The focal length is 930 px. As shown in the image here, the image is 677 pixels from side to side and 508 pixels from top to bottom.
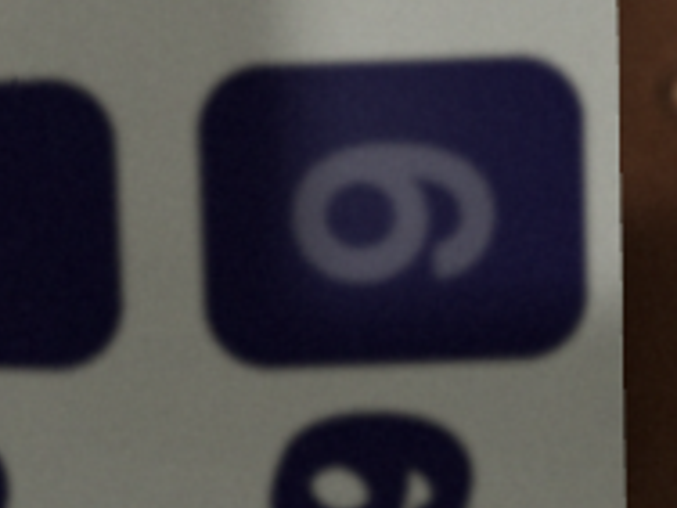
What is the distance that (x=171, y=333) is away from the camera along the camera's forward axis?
70mm

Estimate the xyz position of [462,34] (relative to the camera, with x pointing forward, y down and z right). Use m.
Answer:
(0.069, -0.016, 0.009)

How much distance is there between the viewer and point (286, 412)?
7.2 cm

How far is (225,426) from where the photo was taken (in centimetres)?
7.1

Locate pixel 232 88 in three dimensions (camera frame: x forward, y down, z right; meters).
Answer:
(0.068, -0.012, -0.008)

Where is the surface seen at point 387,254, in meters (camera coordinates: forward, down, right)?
(0.071, 0.000, 0.003)

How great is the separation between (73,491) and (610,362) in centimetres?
4.2

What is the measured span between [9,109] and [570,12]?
4.2 centimetres

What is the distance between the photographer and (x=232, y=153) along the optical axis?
2.69 inches

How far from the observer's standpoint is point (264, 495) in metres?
0.072

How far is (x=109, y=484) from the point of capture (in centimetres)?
7.1

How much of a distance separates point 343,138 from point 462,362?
0.063 ft

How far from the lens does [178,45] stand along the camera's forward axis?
6.7 cm

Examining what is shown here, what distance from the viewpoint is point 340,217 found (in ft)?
0.230

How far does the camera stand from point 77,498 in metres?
0.071

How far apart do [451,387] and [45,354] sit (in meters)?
0.031

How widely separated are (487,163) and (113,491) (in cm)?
3.8
